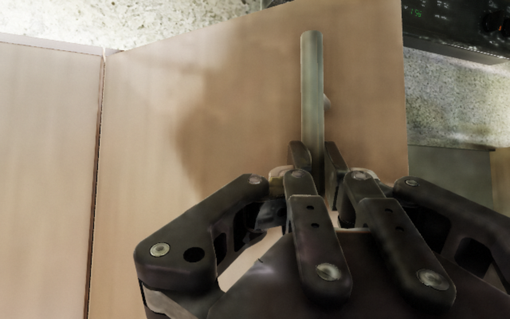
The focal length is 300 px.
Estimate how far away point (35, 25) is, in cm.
52.6
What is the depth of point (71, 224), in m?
0.263
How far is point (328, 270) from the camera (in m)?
0.072
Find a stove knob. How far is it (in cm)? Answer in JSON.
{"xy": [490, 20], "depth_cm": 77.8}
